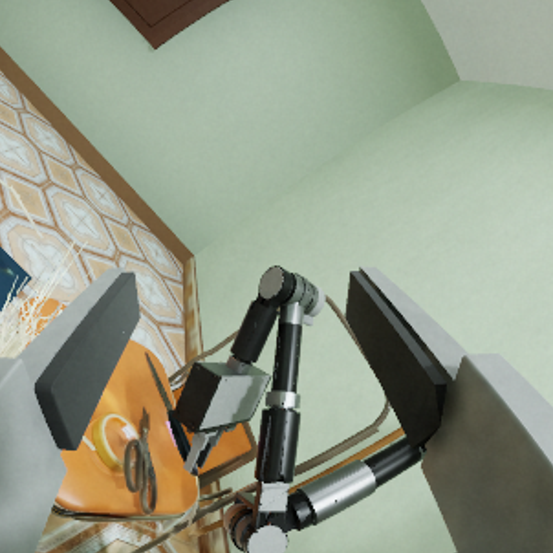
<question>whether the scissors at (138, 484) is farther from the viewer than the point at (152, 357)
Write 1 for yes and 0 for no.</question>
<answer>0</answer>
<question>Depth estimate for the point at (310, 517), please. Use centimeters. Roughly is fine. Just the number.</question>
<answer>45</answer>
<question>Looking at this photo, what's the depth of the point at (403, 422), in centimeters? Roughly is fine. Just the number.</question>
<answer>5</answer>
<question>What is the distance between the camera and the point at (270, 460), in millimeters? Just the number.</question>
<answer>414</answer>
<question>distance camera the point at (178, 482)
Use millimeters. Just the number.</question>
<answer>539</answer>
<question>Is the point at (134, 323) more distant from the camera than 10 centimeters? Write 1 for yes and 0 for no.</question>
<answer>0</answer>
